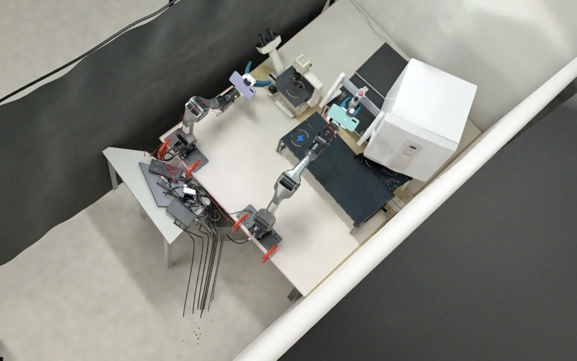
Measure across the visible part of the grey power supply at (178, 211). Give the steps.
Physical span ≈ 14.6 cm
Opposite edges: (169, 204), (192, 222)
Span in the image = √((192 - 169)² + (222 - 204)²) = 29 px
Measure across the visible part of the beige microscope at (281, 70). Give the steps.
Physical span ≈ 41.7 cm
Opposite edges: (256, 44), (314, 104)
Span in the image = √((314 - 256)² + (104 - 44)²) = 83 px
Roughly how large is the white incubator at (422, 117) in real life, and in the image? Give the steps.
Physical span ≈ 55.1 cm
Opposite edges: (399, 173), (443, 71)
Span in the image = √((443 - 399)² + (173 - 71)²) = 111 px
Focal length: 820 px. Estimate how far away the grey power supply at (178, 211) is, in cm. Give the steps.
Distance from the camera = focal length · physical span / span in the image = 820 · 14.6 / 29 = 412.8 cm
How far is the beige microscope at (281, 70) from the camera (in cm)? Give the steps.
Distance from the camera = focal length · physical span / span in the image = 820 · 41.7 / 83 = 412.0 cm
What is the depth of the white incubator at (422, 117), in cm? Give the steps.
Distance from the camera = focal length · physical span / span in the image = 820 · 55.1 / 111 = 407.0 cm
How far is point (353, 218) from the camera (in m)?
4.03
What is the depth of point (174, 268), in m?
4.74
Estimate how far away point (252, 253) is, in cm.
483.5
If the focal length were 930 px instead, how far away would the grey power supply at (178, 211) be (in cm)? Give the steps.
Distance from the camera = focal length · physical span / span in the image = 930 · 14.6 / 29 = 468.2 cm
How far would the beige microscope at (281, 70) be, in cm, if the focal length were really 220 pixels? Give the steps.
Distance from the camera = focal length · physical span / span in the image = 220 · 41.7 / 83 = 110.5 cm
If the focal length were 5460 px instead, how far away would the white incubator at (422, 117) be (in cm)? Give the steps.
Distance from the camera = focal length · physical span / span in the image = 5460 · 55.1 / 111 = 2710.3 cm
